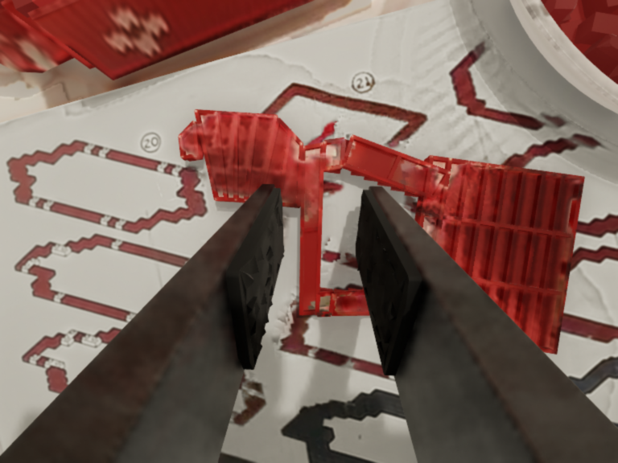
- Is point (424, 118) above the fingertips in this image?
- yes
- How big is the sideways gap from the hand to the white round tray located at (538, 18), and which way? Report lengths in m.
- right by 0.060 m
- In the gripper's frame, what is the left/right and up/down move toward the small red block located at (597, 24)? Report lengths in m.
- right by 0.080 m; up by 0.056 m
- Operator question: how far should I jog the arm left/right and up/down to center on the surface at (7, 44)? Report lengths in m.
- left by 0.103 m; up by 0.052 m
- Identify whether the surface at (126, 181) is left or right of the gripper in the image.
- left
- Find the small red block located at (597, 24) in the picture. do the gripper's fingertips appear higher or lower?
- lower
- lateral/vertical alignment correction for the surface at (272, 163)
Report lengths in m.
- left by 0.017 m; up by 0.017 m
